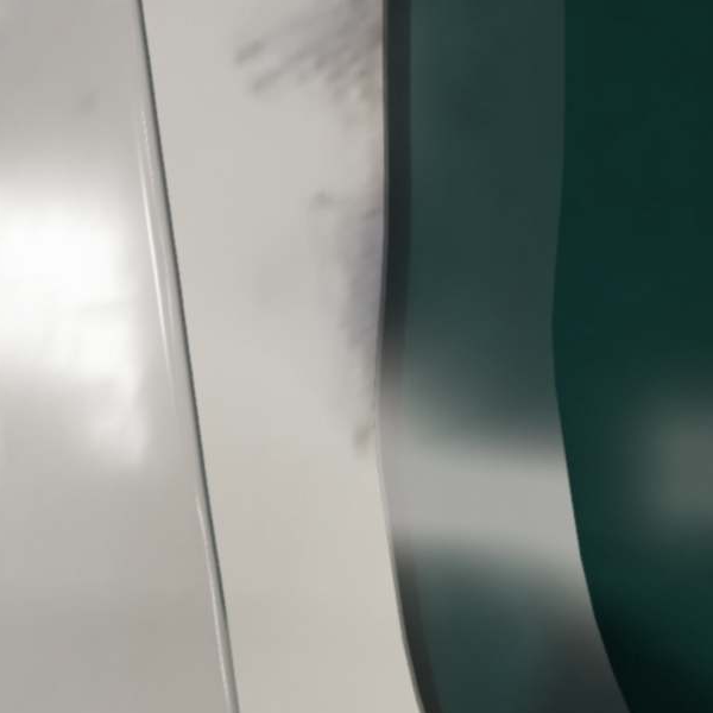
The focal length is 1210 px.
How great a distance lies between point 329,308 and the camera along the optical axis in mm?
215

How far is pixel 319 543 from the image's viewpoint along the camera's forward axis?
21.1 cm

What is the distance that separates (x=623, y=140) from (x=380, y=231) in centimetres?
4.6

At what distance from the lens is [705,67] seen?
0.720 feet

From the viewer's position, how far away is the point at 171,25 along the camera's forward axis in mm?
216

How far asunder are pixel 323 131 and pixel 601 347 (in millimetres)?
62

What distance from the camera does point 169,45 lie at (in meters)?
0.216

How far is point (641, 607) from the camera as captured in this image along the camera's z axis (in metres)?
0.212

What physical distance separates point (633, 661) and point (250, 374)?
8.4 cm

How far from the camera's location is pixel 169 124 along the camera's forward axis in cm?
21.5

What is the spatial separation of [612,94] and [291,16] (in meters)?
0.058

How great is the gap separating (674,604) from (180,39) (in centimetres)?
13.1

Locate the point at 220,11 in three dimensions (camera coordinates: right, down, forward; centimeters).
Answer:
(-2.4, -6.1, 21.8)

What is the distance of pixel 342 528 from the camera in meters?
0.212

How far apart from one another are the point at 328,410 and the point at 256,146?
4.8 cm

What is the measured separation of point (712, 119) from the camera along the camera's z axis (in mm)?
219

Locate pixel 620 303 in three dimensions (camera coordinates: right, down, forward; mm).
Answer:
(46, -9, 217)

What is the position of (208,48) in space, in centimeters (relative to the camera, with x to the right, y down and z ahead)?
(-2.6, -5.4, 21.7)
